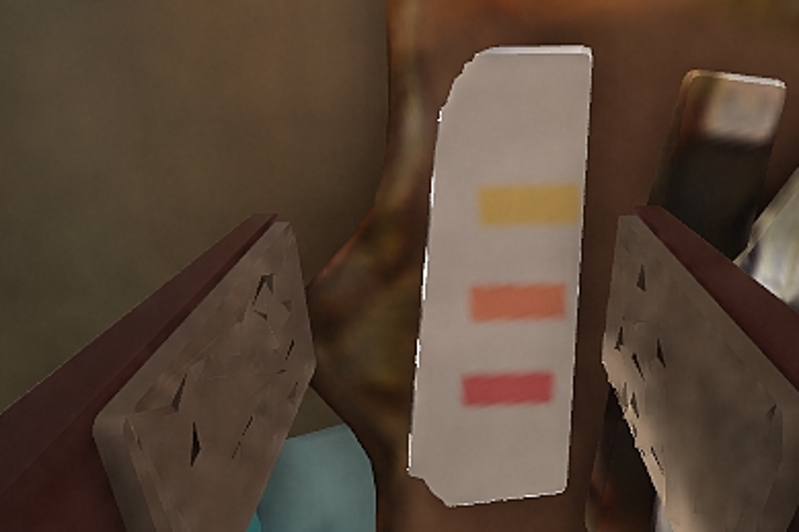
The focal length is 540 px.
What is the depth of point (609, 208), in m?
0.097
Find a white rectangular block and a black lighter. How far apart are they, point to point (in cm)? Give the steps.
White rectangular block: at (489, 229), depth ≈ 8.2 cm
Black lighter: at (719, 185), depth ≈ 9.1 cm
Difference across the image ≈ 4.0 cm
Depth difference = 9.1 − 8.2 = 0.9 cm
Straight-line distance = √(difference across the image² + depth difference²) = √(4.0² + 0.9²) = 4.1 cm
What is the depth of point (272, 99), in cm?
9.7
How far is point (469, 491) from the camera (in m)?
0.097
